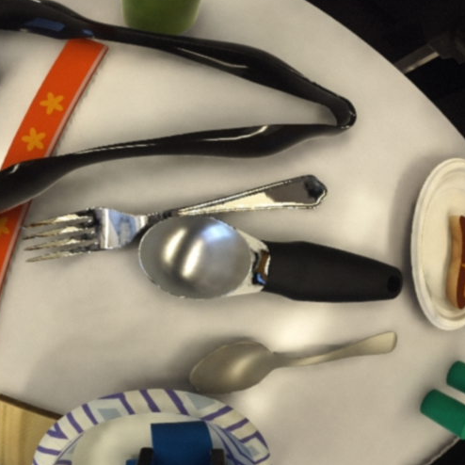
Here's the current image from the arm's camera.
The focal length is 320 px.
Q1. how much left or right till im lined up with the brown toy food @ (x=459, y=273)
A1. 23.0 cm to the right.

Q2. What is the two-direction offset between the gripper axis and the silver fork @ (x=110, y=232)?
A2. 4.3 cm to the left; 12.3 cm up.

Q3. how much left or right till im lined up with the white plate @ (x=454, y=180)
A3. 22.8 cm to the right.

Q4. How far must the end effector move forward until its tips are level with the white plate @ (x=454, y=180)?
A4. 5.4 cm.

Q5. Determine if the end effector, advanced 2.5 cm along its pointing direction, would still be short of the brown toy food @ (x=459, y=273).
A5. Yep.

